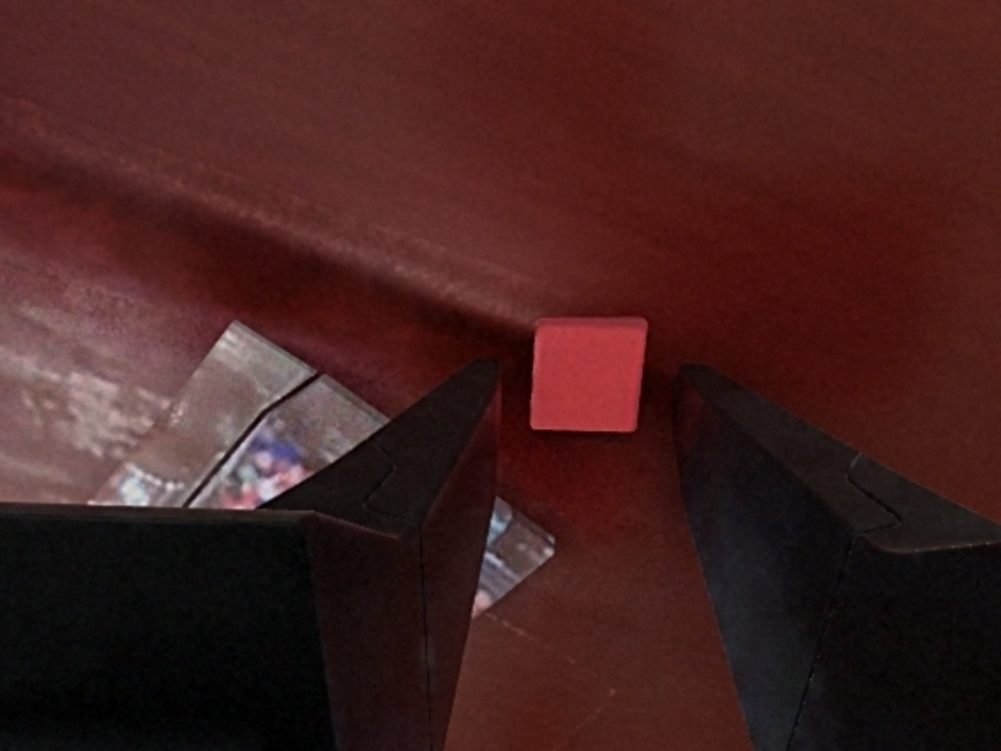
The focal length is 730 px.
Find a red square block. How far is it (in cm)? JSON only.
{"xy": [567, 379], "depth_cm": 11.0}
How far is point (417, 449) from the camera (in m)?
0.07
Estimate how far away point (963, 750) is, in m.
0.05
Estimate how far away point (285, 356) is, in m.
0.11
